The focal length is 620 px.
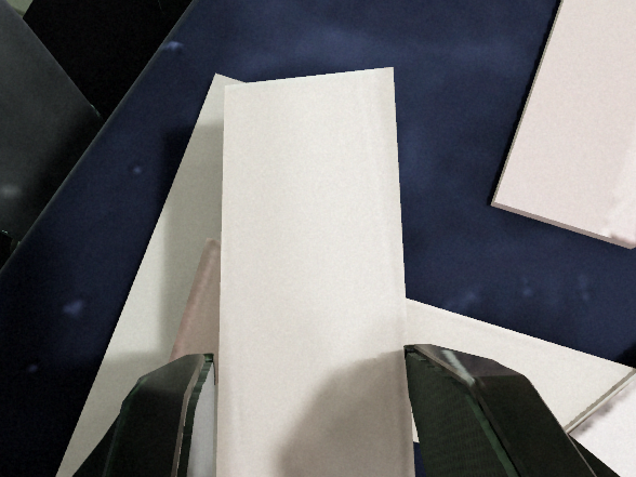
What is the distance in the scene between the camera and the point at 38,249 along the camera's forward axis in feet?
0.44

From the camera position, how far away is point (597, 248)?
0.15 metres

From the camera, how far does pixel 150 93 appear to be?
0.15 m

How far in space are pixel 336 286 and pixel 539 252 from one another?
0.201 feet

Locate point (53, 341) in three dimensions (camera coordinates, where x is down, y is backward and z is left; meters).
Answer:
(0.022, -0.130, 0.057)

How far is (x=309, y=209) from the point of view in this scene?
10.9 centimetres

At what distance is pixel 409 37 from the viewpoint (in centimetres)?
15.7

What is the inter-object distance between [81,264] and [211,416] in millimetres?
59

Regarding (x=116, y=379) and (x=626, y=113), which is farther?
(x=626, y=113)

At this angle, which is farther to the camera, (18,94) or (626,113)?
(18,94)

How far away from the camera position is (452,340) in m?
0.13

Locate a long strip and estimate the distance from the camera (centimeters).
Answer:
(319,291), 10.5 centimeters

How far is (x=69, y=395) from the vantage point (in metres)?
0.13

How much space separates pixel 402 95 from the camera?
152mm

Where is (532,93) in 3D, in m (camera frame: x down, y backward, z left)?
(-0.034, -0.152, -0.050)

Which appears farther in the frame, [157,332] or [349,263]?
[157,332]

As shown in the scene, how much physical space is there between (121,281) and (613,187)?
0.11 metres

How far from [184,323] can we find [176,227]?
0.86 inches
